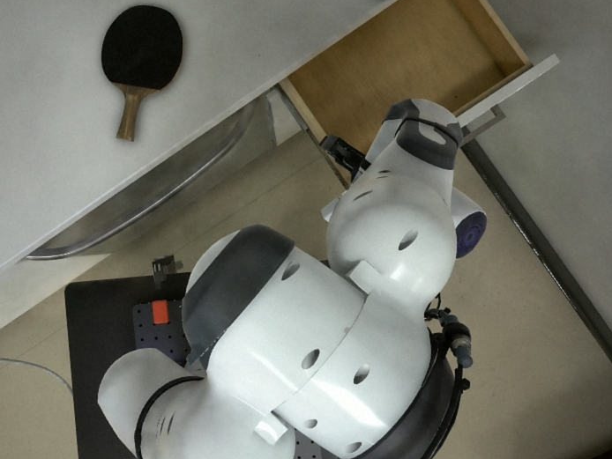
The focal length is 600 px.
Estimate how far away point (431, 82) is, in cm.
122.1
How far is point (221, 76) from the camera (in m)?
1.103
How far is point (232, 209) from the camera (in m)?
1.969
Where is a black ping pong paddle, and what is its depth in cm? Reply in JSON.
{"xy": [147, 60], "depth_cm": 110.7}
